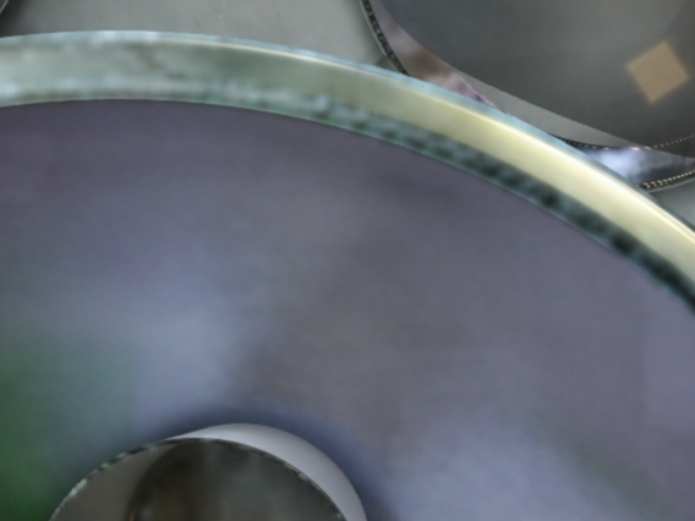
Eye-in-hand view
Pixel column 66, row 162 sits 0.111m from the camera.
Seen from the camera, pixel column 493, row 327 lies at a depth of 0.127m.
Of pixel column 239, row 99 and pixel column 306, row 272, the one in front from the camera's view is pixel column 239, row 99.
